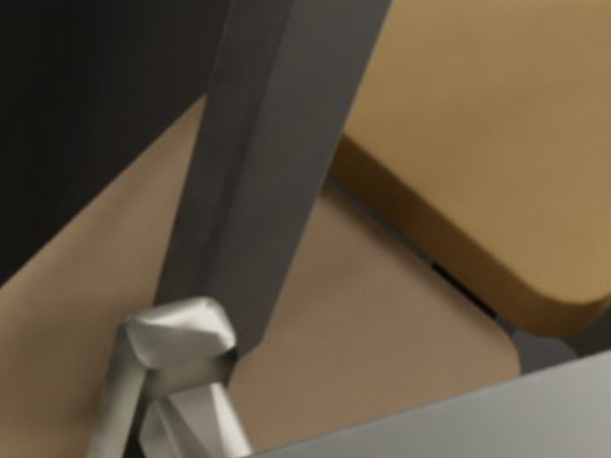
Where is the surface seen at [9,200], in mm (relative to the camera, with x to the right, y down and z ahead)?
(-86, -8, 441)

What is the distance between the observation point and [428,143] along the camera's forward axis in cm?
60.0

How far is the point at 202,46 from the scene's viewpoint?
0.54 metres

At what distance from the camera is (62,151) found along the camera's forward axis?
462 millimetres

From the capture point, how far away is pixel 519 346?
1.45 meters

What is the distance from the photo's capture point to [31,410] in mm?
516

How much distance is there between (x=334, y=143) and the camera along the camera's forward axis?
46.0 cm

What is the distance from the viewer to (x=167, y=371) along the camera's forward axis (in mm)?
176

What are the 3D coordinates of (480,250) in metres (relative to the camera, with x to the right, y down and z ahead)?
(0.065, 0.008, 0.576)

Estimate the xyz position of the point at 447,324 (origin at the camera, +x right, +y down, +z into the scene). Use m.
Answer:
(0.053, 0.036, 0.576)

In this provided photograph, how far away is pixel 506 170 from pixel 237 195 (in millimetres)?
196

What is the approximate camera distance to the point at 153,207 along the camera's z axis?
0.58 metres

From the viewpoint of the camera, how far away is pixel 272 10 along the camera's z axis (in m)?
0.37
